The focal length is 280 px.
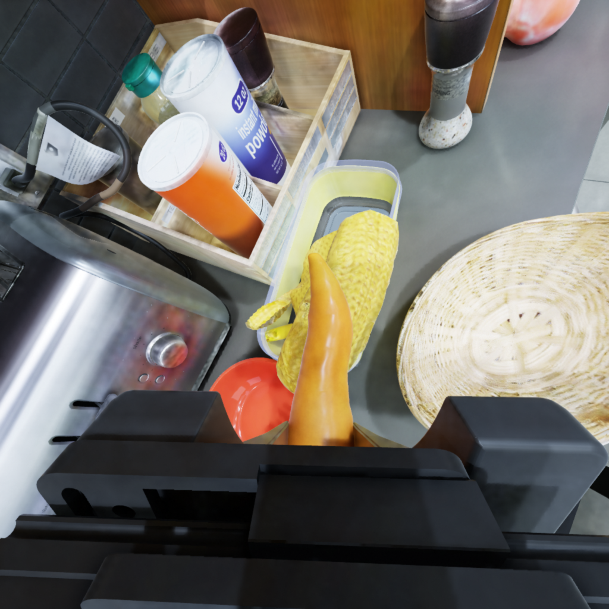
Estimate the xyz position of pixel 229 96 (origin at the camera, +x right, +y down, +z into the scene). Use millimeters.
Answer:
(-75, -209, 279)

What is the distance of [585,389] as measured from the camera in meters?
0.234

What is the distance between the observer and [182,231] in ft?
1.282

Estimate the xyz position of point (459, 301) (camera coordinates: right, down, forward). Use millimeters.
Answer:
(161, -3, 288)

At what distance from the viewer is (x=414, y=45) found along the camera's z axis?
0.313 m

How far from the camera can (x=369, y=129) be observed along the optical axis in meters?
0.405

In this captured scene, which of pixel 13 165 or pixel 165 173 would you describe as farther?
pixel 13 165

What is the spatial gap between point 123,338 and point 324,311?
21.5 centimetres

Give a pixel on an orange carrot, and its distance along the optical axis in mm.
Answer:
[311,416], 135 mm

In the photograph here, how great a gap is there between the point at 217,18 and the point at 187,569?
0.556 metres

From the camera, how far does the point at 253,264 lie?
311 mm

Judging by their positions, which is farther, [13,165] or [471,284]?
[13,165]

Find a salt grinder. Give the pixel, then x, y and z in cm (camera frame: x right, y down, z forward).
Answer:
(452, 75), at (14.7, -22.8, 27.7)

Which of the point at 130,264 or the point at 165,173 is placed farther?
the point at 130,264

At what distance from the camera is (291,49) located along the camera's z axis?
0.365 metres

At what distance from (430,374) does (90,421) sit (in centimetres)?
32.3

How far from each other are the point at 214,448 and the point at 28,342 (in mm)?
275

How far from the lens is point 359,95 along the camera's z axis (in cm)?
40.0

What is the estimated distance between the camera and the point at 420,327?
268mm
